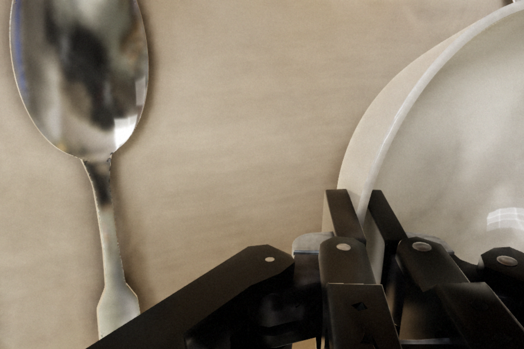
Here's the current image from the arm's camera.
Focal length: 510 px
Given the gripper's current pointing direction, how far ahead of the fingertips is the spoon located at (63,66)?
0.015 m
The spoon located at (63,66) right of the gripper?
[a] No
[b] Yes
[a] No
